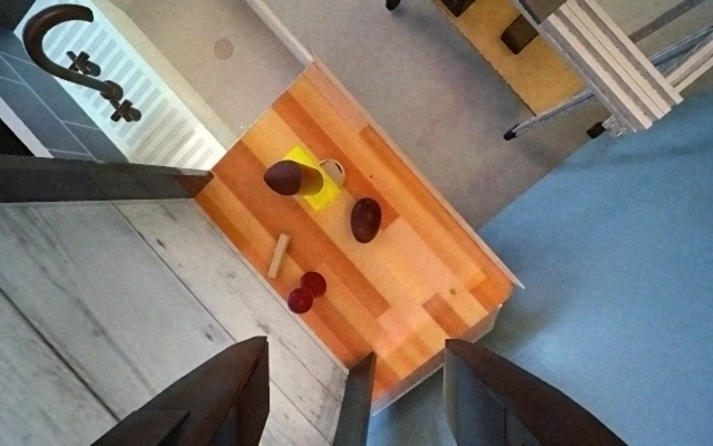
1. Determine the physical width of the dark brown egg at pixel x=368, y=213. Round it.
4 centimetres
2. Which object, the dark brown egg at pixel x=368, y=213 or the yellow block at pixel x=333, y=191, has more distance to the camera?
the dark brown egg
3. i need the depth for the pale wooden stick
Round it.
38 centimetres
